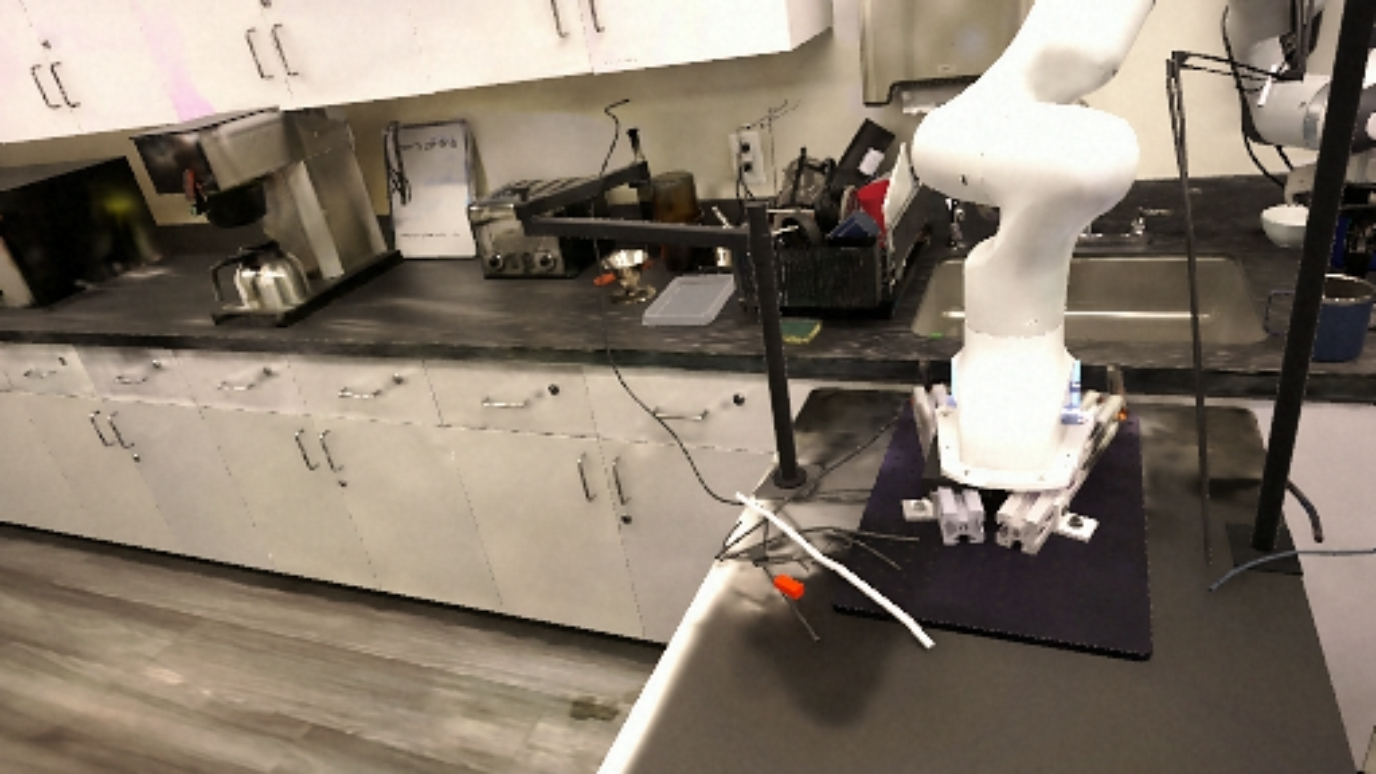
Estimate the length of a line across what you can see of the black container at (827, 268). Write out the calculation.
Actual size ≈ 12.4 cm
Endpoints: (827, 236), (827, 305)
Size in pixels = 305 - 236 = 69 px
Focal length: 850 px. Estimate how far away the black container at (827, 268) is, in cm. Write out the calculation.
Distance from the camera = focal length · actual size / size in pixels = 850 · 12.4 / 69 = 152.8 cm
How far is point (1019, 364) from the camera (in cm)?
97.5
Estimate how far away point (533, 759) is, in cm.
188.1
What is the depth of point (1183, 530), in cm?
94.9
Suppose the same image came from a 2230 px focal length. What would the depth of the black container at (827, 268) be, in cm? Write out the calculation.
Distance from the camera = focal length · actual size / size in pixels = 2230 · 12.4 / 69 = 400.8 cm
